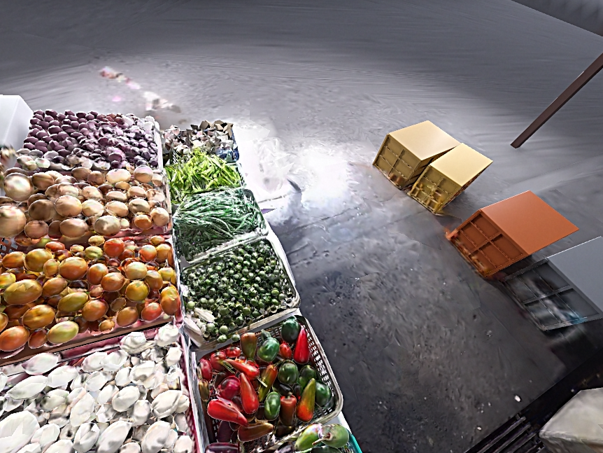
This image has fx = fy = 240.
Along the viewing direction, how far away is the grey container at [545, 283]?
Around 132.9 cm.
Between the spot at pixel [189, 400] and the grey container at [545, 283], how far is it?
Around 167.2 cm.
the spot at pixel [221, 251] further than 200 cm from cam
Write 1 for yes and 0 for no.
0
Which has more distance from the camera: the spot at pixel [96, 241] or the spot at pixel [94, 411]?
The spot at pixel [96, 241].
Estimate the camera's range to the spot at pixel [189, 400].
Around 53.9 cm.
